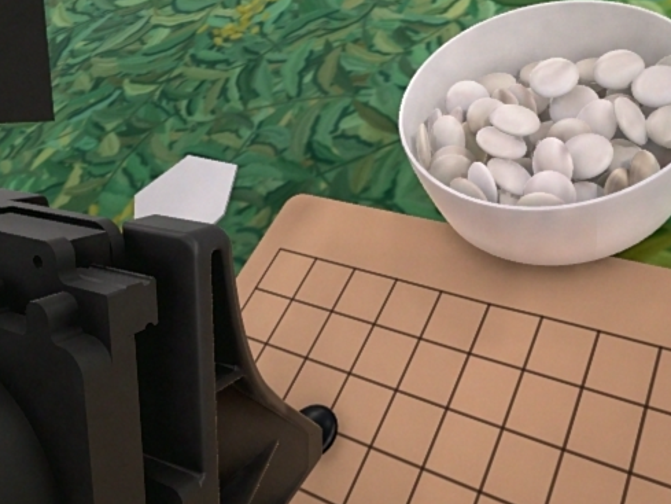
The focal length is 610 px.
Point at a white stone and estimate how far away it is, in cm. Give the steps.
Pixel: (555, 81)
Endpoints: (538, 94), (570, 61)
Size in the image = sqrt((570 - 538)^2 + (94 - 61)^2) = 46 px
True size ≈ 2.1 cm
Depth = focal length * true size / size in the image = 610 * 2.1 / 46 = 27.8 cm
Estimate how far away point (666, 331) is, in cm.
23.0
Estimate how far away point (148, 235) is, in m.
0.120
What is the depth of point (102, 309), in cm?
10.2
